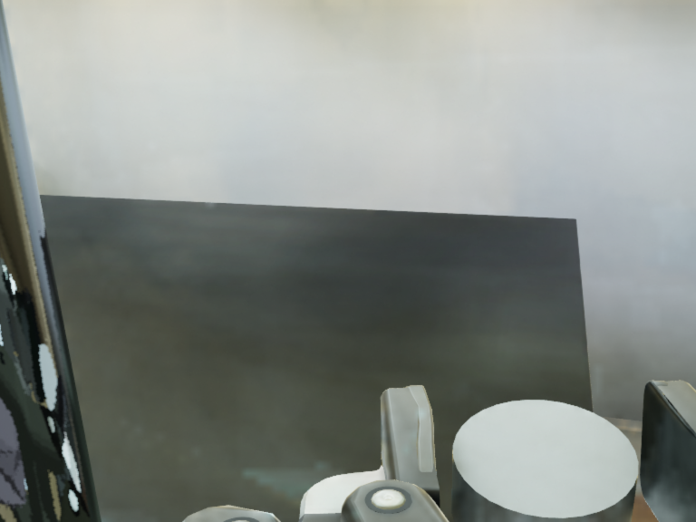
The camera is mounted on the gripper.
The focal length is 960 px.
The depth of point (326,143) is 0.913 m.
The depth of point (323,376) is 0.526 m.
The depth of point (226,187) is 0.962 m.
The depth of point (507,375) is 0.521 m.
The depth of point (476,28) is 0.828 m.
